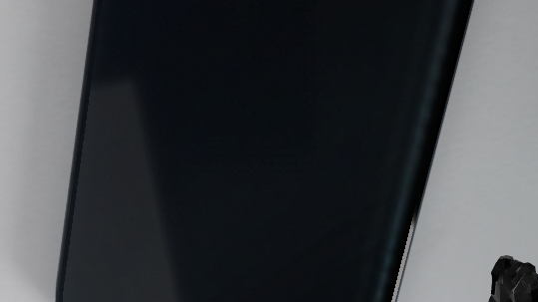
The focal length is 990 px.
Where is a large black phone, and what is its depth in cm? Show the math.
Location: (269, 193)
Edge pixels: (86, 51), (450, 98)
Size in the image = √((450 − 86)² + (98 − 51)²) = 367 px
True size ≈ 8.0 cm
Depth = focal length × true size ÷ size in the image = 990 × 8.0 ÷ 367 = 21.6 cm
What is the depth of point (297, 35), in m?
0.213
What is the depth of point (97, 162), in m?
0.222
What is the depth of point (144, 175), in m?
0.223
